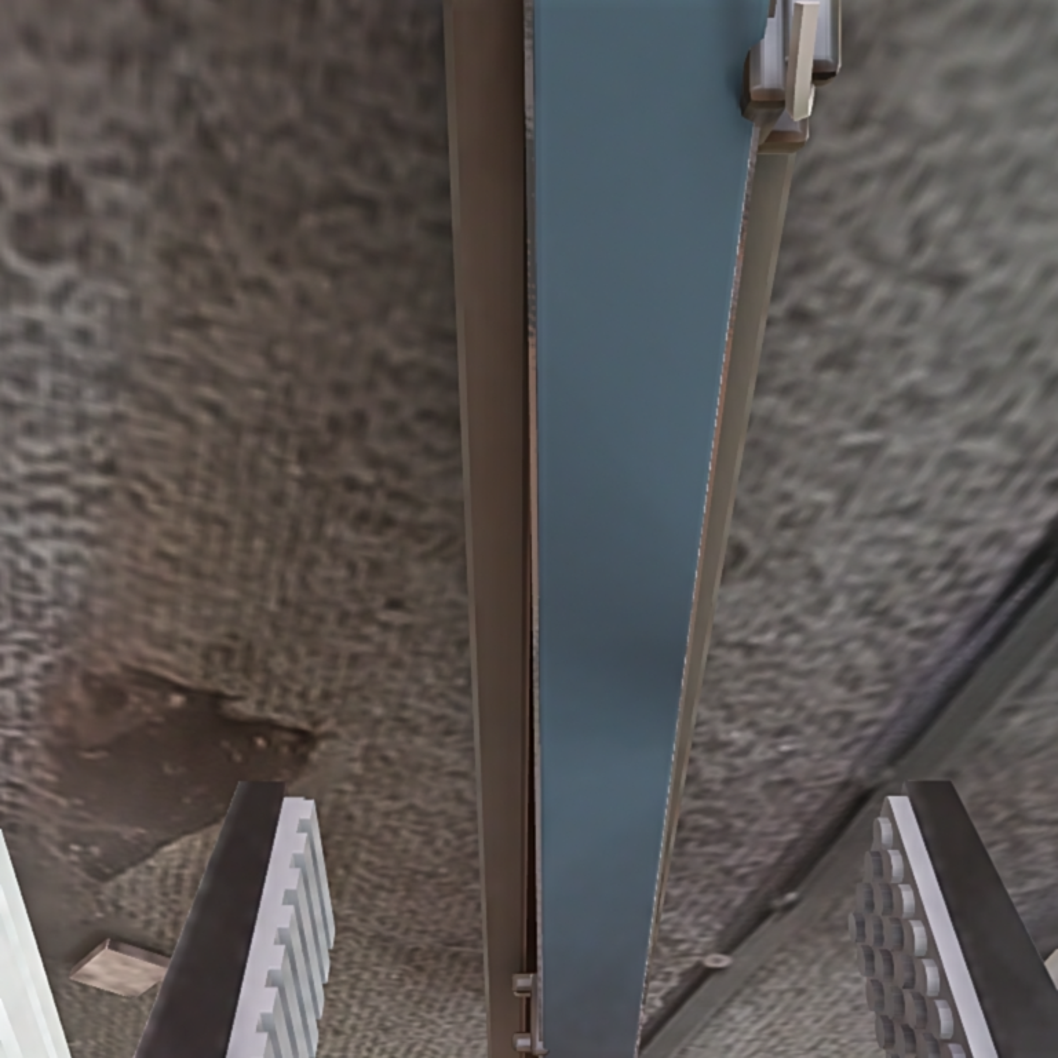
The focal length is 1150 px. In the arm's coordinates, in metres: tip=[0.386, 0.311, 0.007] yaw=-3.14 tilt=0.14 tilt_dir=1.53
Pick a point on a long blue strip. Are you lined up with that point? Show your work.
Long blue strip: at (664, 124)
Where the gripper would land: (586, 710)
Error right in the picture ≈ 0.003 m
Error up in the picture ≈ 0.072 m
Picture right, in the arm's axes = (cos(yaw), sin(yaw)) = (cos(-3.14), sin(-3.14)) = (-1.000, -0.002)
Picture up, in the arm's axes = (-sin(yaw), cos(yaw)) = (0.002, -1.000)
Move = error right · picture right + error up · picture up = 0.003 · (-1.000, -0.002) + 0.072 · (0.002, -1.000) = (-0.003, -0.072) m
New position = tip + move = (0.386, 0.311) + (-0.003, -0.072) = (0.383, 0.239) m
Distance to move = √((-0.003)² + (-0.072)²) = 0.072 m
Lined up (within 0.02 m)? 0.072 ≥ 0.02, so no
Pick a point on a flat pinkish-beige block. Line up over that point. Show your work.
Flat pinkish-beige block: at (105, 969)
Where the gripper would land: (586, 710)
Error right in the picture ≈ -0.110 m
Error up in the picture ≈ -0.162 m
Picture right, in the arm's axes = (cos(yaw), sin(yaw)) = (cos(-3.14), sin(-3.14)) = (-1.000, -0.002)
Picture up, in the arm's axes = (-sin(yaw), cos(yaw)) = (0.002, -1.000)
Move = error right · picture right + error up · picture up = -0.110 · (-1.000, -0.002) + (-0.162) · (0.002, -1.000) = (0.110, 0.162) m
New position = tip + move = (0.386, 0.311) + (0.110, 0.162) = (0.496, 0.473) m
Distance to move = √(0.110² + 0.162²) = 0.196 m
Lined up to begin with (within 0.02 m)? 0.196 ≥ 0.02, so no
